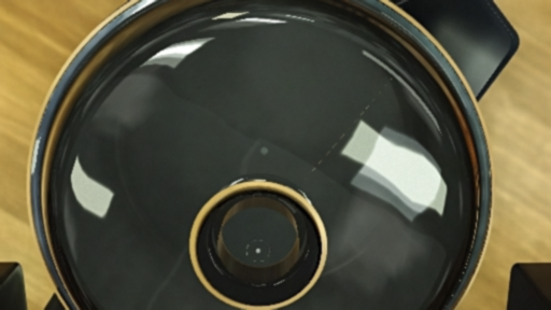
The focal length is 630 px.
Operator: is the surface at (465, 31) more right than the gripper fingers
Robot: yes
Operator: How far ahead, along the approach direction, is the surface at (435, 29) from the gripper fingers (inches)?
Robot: 2.3 inches
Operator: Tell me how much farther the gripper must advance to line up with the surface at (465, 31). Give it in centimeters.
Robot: 5.8 centimeters
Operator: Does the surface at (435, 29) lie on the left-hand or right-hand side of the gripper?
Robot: right
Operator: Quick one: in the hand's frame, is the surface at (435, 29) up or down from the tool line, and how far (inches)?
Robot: up 1.7 inches
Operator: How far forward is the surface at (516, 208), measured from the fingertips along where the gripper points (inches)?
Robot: 4.5 inches
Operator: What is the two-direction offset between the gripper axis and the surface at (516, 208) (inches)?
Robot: right 3.6 inches, down 1.0 inches
